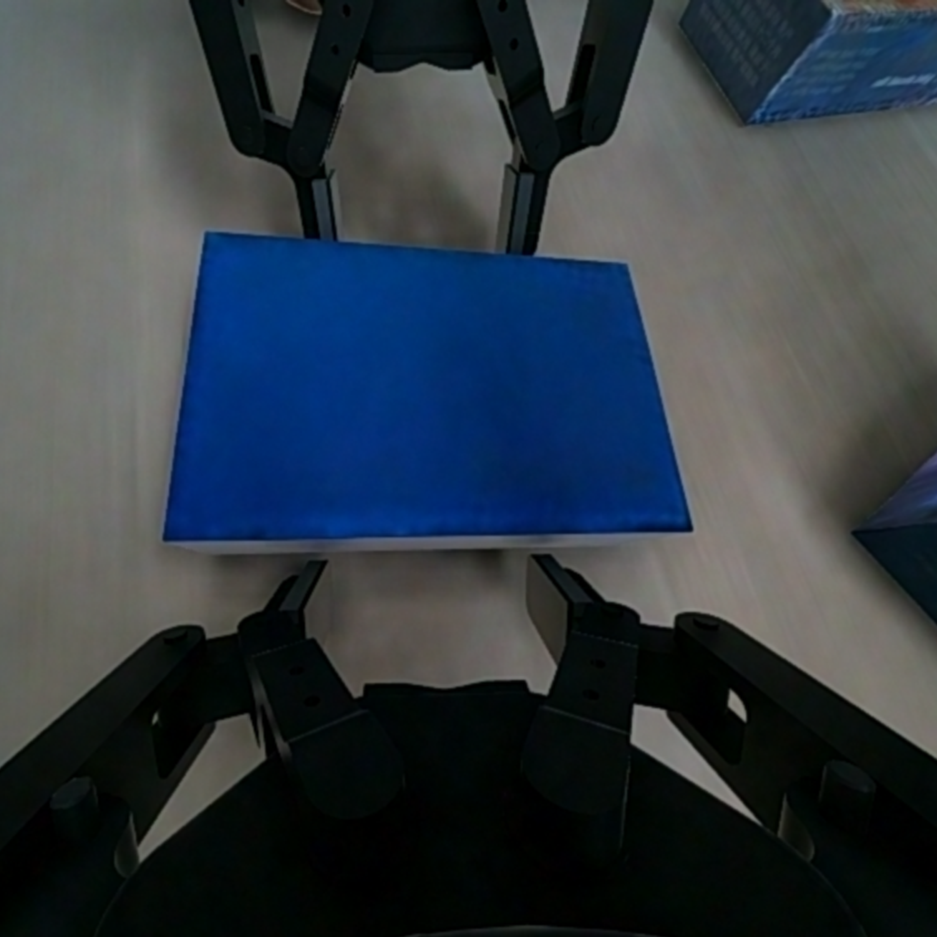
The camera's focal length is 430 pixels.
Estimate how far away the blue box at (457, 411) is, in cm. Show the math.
True size ≈ 15.6 cm
Edge pixels: (182, 390), (668, 428)
Size in pixels = √((668 − 182)² + (428 − 390)²) = 487 px
Distance from the camera = focal length × true size / size in pixels = 430 × 15.6 / 487 = 13.8 cm
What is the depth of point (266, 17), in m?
0.243
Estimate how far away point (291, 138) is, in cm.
14.7
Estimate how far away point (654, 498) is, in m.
0.137
